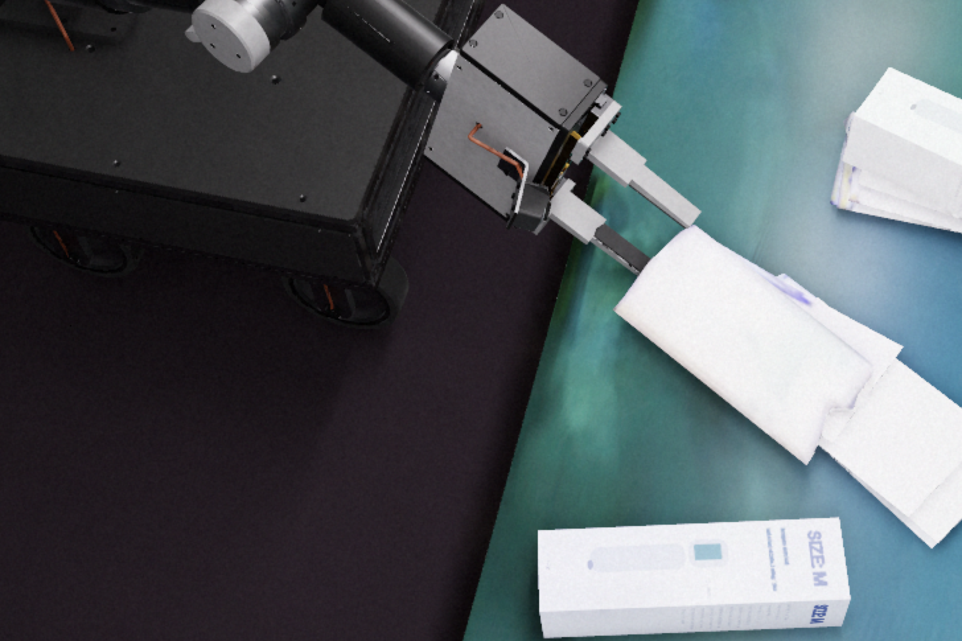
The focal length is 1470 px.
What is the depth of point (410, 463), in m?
1.753
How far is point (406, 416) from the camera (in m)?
1.786
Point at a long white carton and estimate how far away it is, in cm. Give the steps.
Position in the image: (664, 563)
Endpoints: (539, 584), (846, 571)
Span in the image = √((846 - 539)² + (584 - 571)²) = 307 px
Actual span ≈ 17.4 cm
Distance from the camera = focal length × actual span / span in the image = 1470 × 17.4 / 307 = 83.3 cm
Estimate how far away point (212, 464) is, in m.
1.770
